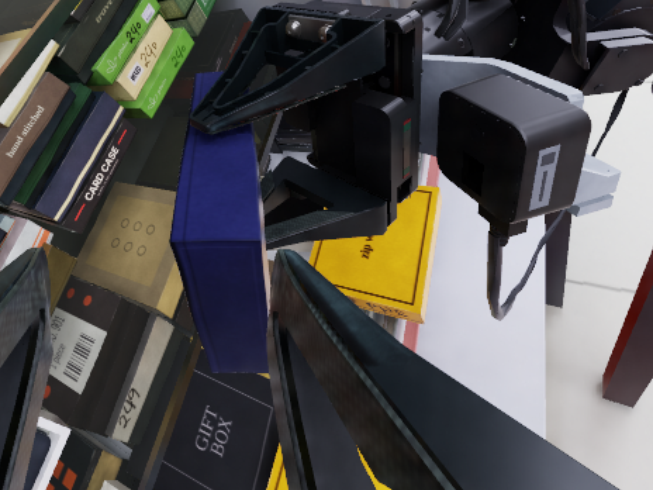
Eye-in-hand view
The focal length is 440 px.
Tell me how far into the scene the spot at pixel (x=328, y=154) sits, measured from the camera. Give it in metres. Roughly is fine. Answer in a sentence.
The camera is 0.26 meters from the spot at pixel (x=328, y=154).
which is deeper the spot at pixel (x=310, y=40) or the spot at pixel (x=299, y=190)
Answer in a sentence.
The spot at pixel (x=299, y=190) is farther.
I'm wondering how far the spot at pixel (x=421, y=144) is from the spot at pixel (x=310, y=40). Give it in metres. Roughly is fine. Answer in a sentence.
It's about 0.08 meters.
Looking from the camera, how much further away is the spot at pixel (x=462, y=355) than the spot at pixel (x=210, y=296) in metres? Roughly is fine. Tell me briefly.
0.35 meters behind.
